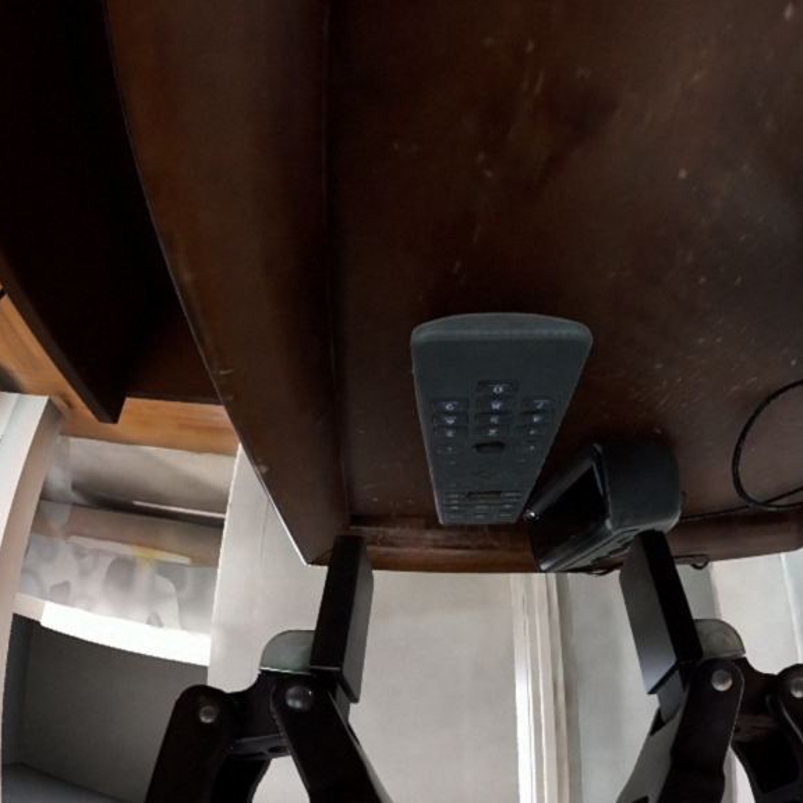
**side-to-side offset of the black clock located at 570,508 from fingertips**
1.7 in to the right.

**Left/right offset of the dark gray remote located at 471,396 with respect to the end effector?**
0.3 in to the left.

**gap between jaw tips and the spot at 575,563?**
About 5.6 in.

**Want to know: the spot at 612,278 or the spot at 77,272, nearer the gripper tips?**
The spot at 612,278.

